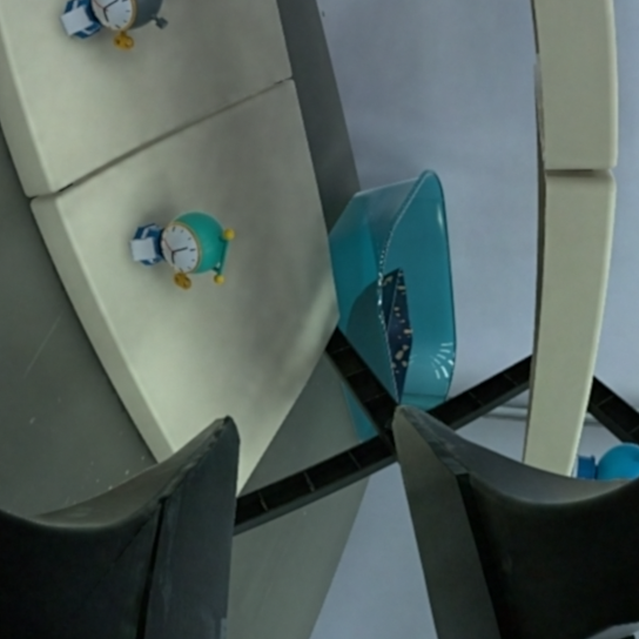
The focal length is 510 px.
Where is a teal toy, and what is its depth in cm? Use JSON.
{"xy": [182, 248], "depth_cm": 21.8}
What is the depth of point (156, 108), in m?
0.248
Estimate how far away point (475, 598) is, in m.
0.072
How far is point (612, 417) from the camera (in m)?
0.334
